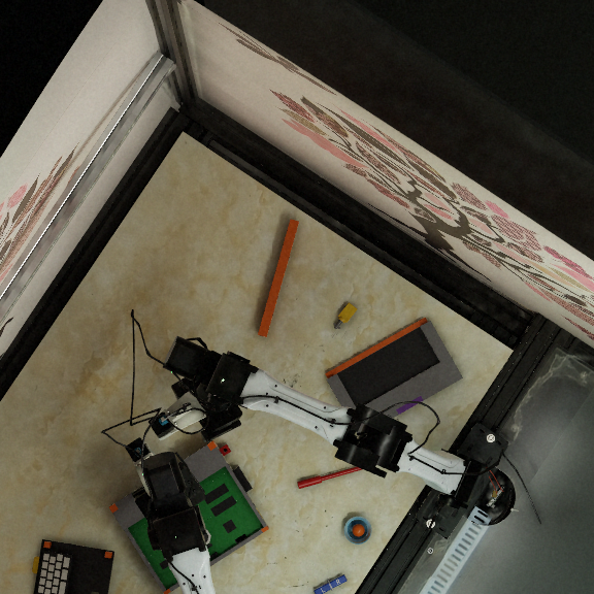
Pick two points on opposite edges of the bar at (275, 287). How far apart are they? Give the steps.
Actual size ~ 21.1 cm
Endpoints: (262, 336), (294, 220)
Apparent size = sqrt((294 - 262)**2 + (336 - 220)**2) = 120 px
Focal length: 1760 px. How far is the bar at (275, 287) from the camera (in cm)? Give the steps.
Distance from the camera = focal length * actual size / apparent size = 1760 * 21.1 / 120 = 309.5 cm
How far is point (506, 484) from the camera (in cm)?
313.1
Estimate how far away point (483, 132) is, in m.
2.409
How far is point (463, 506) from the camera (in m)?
2.974
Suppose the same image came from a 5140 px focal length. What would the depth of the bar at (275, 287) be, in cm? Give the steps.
Distance from the camera = focal length * actual size / apparent size = 5140 * 21.1 / 120 = 903.8 cm
